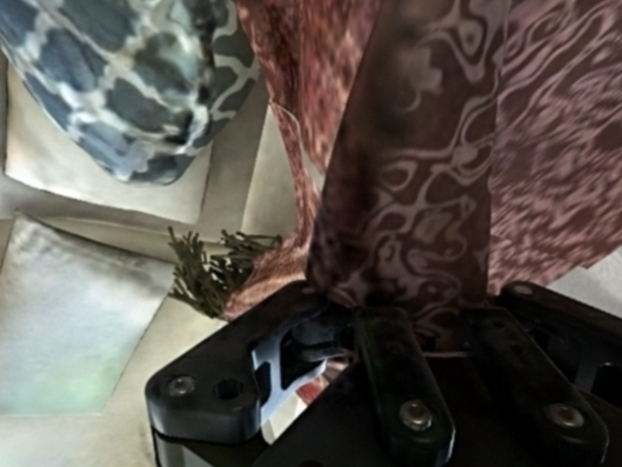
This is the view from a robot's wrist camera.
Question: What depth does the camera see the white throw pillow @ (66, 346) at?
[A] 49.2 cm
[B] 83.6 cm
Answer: [B]

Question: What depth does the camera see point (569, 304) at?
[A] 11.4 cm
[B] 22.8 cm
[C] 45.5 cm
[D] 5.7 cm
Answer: [A]

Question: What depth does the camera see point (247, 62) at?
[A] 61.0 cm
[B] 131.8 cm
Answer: [A]

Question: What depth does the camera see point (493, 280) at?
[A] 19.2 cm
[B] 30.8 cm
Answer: [A]

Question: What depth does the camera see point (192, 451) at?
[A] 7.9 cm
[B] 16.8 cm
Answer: [A]

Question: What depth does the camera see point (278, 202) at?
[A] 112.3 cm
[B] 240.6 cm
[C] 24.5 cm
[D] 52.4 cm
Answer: [D]

